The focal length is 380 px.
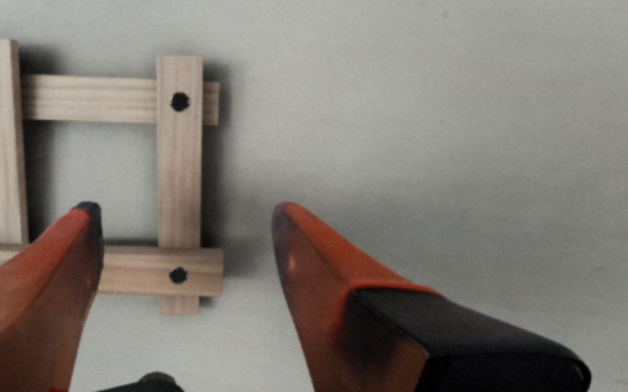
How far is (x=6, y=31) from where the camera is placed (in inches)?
4.39

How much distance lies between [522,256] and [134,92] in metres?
0.192

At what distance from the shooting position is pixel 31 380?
0.058m

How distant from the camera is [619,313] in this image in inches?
9.67

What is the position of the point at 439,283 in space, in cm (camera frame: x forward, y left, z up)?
(20.8, -4.6, -3.6)

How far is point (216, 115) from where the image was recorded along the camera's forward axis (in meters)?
0.144

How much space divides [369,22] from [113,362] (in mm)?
187

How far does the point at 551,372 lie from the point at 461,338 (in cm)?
1.1

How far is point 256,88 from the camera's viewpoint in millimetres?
155

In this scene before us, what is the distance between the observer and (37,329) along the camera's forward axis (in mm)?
59

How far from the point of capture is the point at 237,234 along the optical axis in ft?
0.549

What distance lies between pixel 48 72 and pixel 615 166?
0.255m

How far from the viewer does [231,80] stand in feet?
0.493

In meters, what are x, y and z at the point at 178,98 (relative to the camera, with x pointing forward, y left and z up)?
(0.130, 0.054, 0.038)

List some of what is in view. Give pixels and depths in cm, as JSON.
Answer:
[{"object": "brown wooden stick", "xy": [127, 270], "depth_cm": 13.7}, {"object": "plain light wooden stick", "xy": [46, 105], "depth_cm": 11.8}, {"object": "plain pale wooden stick", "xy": [0, 210], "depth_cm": 11.8}]
